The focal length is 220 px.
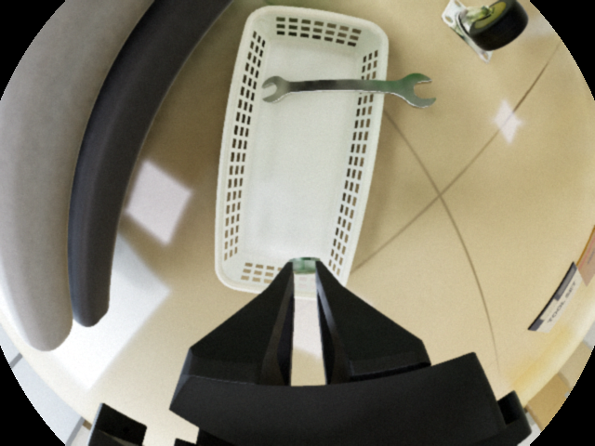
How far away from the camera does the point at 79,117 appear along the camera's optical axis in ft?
0.261

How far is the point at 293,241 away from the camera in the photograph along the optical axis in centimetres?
24.8

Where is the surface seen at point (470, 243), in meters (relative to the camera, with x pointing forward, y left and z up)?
(0.254, -0.253, -0.031)

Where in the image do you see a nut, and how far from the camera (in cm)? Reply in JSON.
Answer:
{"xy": [299, 266], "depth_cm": 10.9}

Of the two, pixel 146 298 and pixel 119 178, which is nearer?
pixel 119 178

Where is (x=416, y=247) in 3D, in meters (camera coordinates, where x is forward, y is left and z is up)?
(0.254, -0.151, -0.031)

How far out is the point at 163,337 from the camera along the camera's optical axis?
30.2 cm

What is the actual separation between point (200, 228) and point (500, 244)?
451 mm

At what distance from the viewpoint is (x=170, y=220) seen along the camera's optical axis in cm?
24.1

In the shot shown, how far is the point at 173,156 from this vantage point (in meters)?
0.219

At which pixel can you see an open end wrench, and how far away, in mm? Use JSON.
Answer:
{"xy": [284, 87], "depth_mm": 184}

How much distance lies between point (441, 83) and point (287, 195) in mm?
237

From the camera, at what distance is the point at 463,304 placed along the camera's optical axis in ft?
0.941

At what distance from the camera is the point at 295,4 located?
0.167 m

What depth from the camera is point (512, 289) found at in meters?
0.287

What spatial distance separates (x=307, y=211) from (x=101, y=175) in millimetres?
203

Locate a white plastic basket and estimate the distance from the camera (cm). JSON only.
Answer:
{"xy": [281, 229], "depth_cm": 24.4}

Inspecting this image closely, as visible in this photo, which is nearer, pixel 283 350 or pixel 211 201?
pixel 283 350

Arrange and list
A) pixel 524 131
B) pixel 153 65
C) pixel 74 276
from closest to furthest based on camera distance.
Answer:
pixel 153 65, pixel 74 276, pixel 524 131

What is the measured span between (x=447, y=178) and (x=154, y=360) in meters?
0.595
